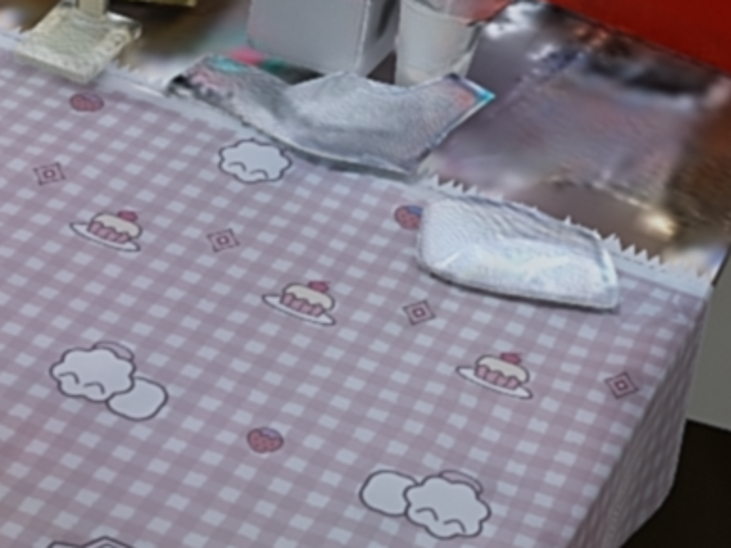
**Estimate the distance between the camera and the cream stand @ (72,38). Answer in m. Return JSON.**
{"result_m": 1.72}

**How far is the white packet @ (533,250) from where the picture was taken? Answer in m. Return JSON.**
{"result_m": 1.55}

**If I'm looking through this camera, how far away is the point at (138,27)? Answer in m. Return JSON.**
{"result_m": 1.75}

**I'd like the distance from the camera to the point at (563,295). Answer in m. Return JSON.**
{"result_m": 1.54}

**Give me the depth of the point at (388,165). Answer in m. Return JSON.**
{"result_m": 1.64}

**Estimate the camera's range to the point at (325,61). Answer in m. Return JSON.**
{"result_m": 1.76}

